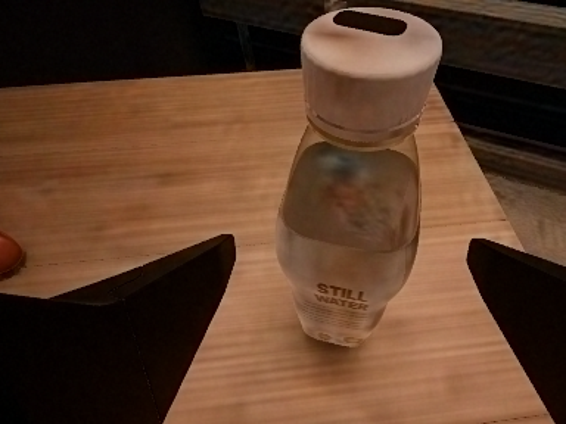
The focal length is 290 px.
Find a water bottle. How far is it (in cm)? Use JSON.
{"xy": [344, 264], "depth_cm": 9.8}
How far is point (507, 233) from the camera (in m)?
0.28
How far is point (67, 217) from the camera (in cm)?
29.2
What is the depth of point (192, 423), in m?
0.20
